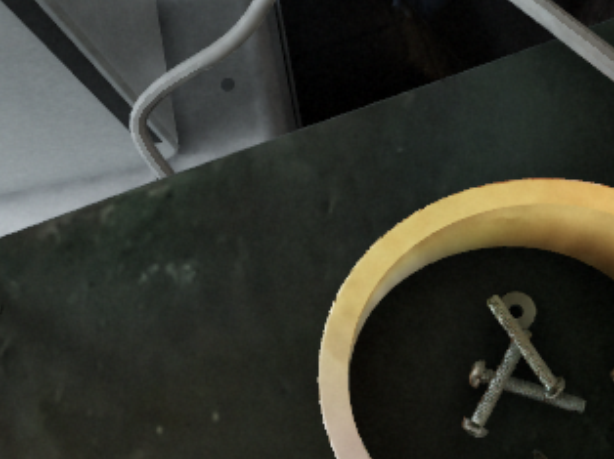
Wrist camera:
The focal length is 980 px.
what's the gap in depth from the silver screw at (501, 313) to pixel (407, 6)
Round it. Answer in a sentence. The distance from the camera to pixel (407, 6) exceeds that to the silver screw at (501, 313) by 91 centimetres.
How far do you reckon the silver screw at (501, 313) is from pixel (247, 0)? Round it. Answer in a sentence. As the crow flies, the silver screw at (501, 313) to pixel (247, 0) is 67 centimetres.
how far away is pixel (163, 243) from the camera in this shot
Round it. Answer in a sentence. The distance from the camera to pixel (163, 243) is 25 centimetres.
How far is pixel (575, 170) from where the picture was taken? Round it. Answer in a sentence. The depth of pixel (575, 170) is 25 centimetres.
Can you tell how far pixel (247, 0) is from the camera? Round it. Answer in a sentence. From where the picture was taken, pixel (247, 0) is about 86 centimetres away.
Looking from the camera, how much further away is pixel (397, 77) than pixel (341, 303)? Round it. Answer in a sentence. From the viewpoint, pixel (397, 77) is farther than pixel (341, 303) by approximately 92 centimetres.
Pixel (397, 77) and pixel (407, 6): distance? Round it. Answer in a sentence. A string stretched from pixel (397, 77) to pixel (407, 6) would measure 9 centimetres.
